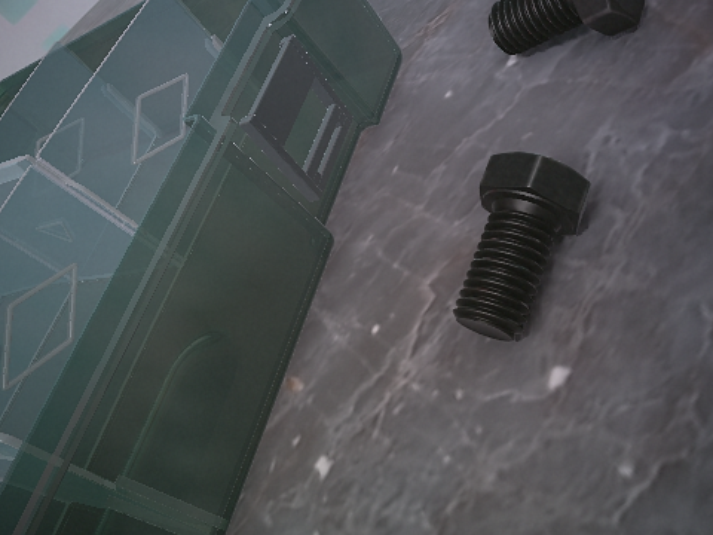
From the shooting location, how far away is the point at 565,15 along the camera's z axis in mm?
163

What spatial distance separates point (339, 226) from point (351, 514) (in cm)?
7.9

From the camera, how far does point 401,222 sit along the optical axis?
17.5 centimetres

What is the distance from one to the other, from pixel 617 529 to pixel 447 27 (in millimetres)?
154

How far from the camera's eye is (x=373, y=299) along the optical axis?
0.166 meters

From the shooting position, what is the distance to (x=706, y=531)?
3.86 inches

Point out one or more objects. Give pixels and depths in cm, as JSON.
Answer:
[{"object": "black screw", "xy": [542, 192], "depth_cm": 12.7}]

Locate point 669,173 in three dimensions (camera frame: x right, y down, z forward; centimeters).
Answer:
(6.0, -1.8, 13.4)

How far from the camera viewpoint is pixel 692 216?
12.6 centimetres

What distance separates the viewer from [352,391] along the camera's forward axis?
0.154 m

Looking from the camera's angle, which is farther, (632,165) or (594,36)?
(594,36)

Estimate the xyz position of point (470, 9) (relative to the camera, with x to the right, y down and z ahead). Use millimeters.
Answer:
(34, -76, 209)

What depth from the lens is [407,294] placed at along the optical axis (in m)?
0.160

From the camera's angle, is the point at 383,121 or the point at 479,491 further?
the point at 383,121

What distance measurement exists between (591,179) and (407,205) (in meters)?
0.048

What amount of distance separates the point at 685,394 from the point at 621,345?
1.4cm

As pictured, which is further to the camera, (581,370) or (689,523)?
(581,370)

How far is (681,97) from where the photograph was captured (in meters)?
0.142
